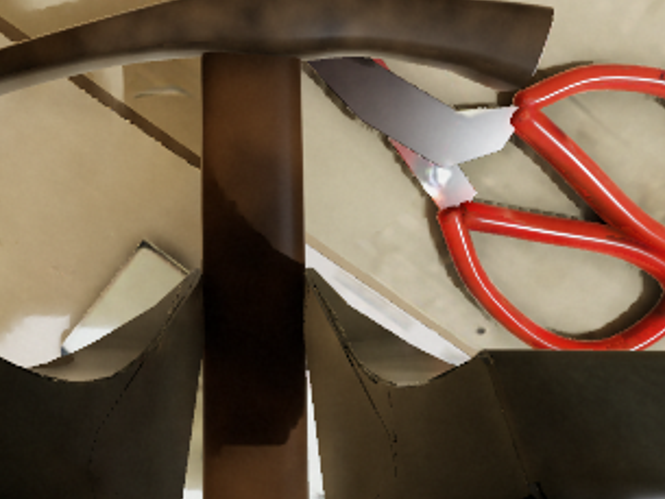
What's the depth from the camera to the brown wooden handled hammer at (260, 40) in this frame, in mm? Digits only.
118

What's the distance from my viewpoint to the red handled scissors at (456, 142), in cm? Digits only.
20

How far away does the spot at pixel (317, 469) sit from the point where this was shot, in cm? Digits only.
24

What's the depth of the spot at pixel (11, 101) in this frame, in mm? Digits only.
177

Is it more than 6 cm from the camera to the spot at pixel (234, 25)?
Yep.

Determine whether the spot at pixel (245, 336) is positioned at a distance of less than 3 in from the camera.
Nope.

